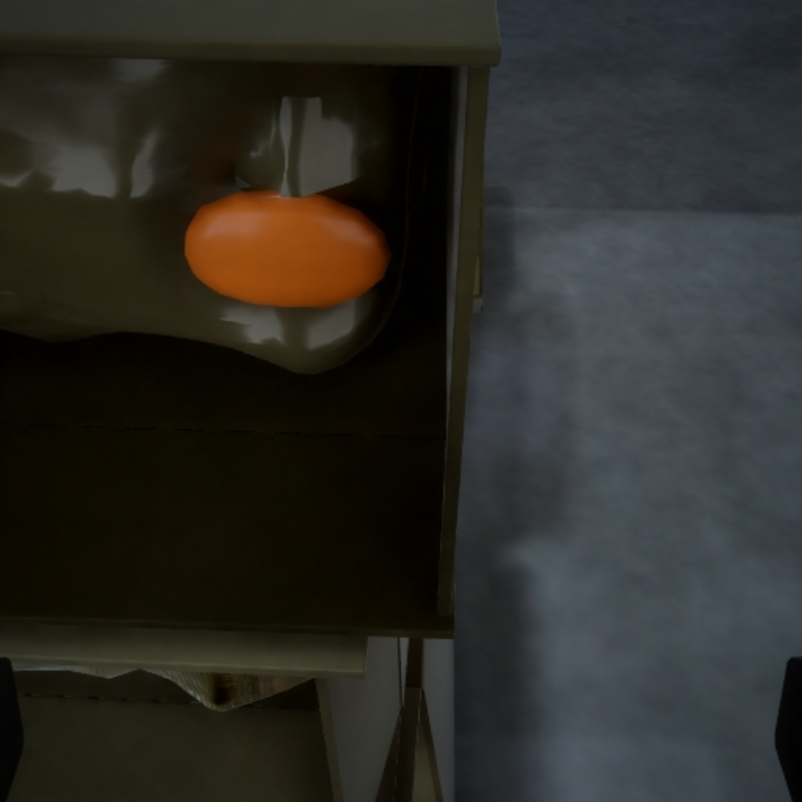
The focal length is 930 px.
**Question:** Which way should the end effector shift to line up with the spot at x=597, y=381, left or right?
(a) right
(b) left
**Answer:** a

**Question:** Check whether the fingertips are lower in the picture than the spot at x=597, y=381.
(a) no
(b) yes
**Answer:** b

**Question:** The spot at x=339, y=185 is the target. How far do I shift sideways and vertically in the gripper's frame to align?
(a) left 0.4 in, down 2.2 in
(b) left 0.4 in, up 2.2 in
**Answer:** b

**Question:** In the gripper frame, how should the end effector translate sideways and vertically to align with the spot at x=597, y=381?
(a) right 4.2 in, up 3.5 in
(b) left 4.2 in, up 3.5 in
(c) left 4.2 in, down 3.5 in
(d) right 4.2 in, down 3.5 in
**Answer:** d

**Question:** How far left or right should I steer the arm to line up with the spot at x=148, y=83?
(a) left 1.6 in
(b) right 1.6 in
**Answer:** a

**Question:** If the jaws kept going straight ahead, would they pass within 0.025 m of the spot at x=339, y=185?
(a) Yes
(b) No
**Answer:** b

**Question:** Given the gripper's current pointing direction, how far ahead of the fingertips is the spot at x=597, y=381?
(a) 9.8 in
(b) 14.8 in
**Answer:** b

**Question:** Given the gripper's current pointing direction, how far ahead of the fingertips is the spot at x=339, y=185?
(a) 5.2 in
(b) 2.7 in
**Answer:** b

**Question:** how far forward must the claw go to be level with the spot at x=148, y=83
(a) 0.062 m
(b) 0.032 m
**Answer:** a

